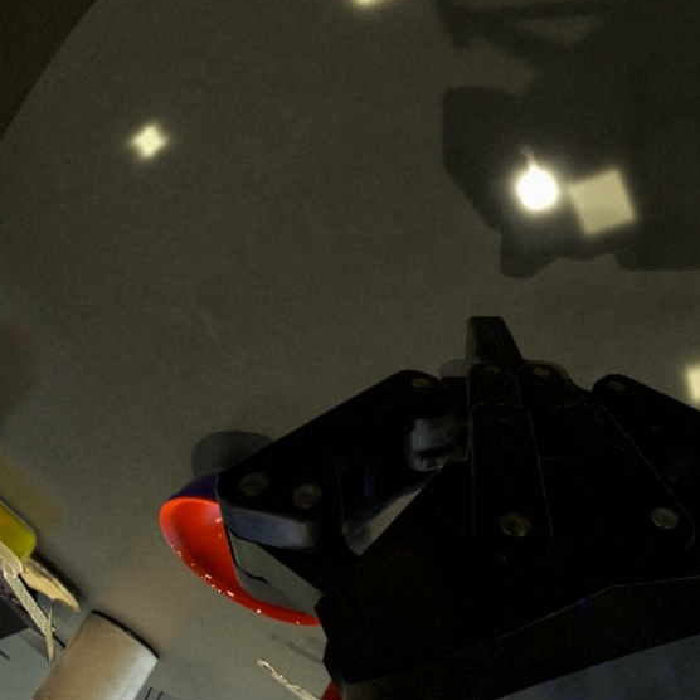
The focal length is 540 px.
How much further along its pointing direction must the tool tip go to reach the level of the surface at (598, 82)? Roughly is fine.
Looks like 2 centimeters.
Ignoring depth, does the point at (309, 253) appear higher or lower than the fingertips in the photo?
In the photo, the point at (309, 253) appears higher than the fingertips.
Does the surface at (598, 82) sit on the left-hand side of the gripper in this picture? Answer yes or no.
No.
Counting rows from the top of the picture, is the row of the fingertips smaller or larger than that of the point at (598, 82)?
The row number is larger for the fingertips.
